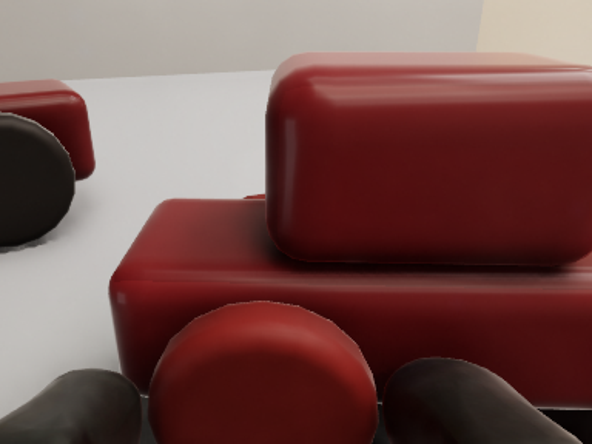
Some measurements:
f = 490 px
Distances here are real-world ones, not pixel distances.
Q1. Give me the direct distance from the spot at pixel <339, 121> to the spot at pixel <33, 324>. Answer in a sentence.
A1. The estimated distance from the spot at pixel <33, 324> to the spot at pixel <339, 121> is 105mm.

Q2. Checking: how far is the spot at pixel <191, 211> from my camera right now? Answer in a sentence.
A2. The range from the camera to the spot at pixel <191, 211> is 95mm.

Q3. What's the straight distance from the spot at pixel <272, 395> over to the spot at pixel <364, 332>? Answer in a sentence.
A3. The vector from the spot at pixel <272, 395> to the spot at pixel <364, 332> has a length of 17mm.

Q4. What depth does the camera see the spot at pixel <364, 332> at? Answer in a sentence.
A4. Relative to the camera, the spot at pixel <364, 332> sits at a depth of 76mm.

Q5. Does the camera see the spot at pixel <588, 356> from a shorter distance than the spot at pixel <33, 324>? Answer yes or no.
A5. yes

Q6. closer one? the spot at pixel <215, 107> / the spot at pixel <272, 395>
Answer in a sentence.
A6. Between the spot at pixel <215, 107> and the spot at pixel <272, 395>, the one that comes first in depth is the spot at pixel <272, 395>.

